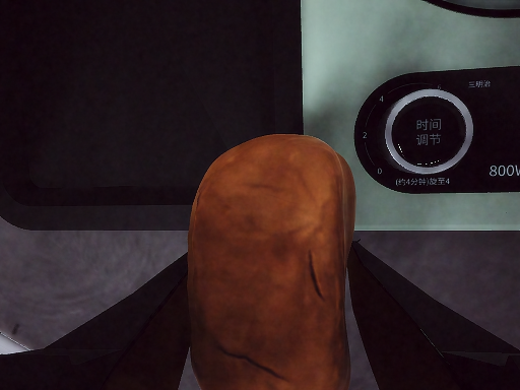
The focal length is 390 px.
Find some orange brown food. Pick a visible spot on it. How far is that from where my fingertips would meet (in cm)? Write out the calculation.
Where the fingertips would meet: at (274, 260), depth ≈ 13.2 cm
Orange brown food: at (287, 277), depth ≈ 9.9 cm
Forward = object depth − fingertip depth = 9.9 − 13.2 = -3.3 cm
Right of the fingertips ≈ 0.2 cm
Down from the fingertips ≈ -0.1 cm
Straight-line distance = √(forward² + right² + down²) = √((-3.3)² + 0.2² + (-0.1)²) = 3.3 cm
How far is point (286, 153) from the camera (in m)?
0.10
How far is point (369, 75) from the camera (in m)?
0.17
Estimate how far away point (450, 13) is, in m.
0.16
